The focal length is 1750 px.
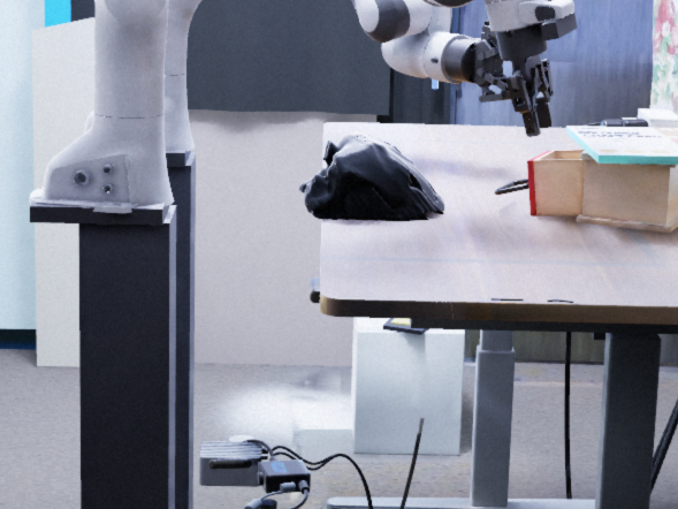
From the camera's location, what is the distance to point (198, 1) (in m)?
3.128

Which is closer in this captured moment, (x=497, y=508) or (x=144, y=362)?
(x=144, y=362)

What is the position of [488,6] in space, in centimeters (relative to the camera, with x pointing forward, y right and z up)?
(271.5, 23.2, 38.5)

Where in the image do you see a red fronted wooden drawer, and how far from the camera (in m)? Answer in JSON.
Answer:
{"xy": [564, 197], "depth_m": 2.776}

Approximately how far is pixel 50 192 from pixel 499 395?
1.409 metres

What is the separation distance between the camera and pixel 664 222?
2.706m

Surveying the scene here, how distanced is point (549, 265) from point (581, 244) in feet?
0.503

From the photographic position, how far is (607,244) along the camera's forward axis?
2.610 metres

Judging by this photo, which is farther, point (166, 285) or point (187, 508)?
point (187, 508)

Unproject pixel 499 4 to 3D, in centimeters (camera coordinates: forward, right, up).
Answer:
(269.5, 24.6, 38.5)

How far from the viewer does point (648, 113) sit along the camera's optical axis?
3.618 metres

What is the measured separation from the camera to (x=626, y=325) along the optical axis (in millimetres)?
2317

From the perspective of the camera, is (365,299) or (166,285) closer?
(365,299)

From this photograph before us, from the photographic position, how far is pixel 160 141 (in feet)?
8.871

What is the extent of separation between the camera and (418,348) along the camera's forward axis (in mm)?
4200

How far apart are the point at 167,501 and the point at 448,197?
68.6 cm

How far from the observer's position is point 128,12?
2557mm

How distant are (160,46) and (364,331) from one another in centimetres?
164.8
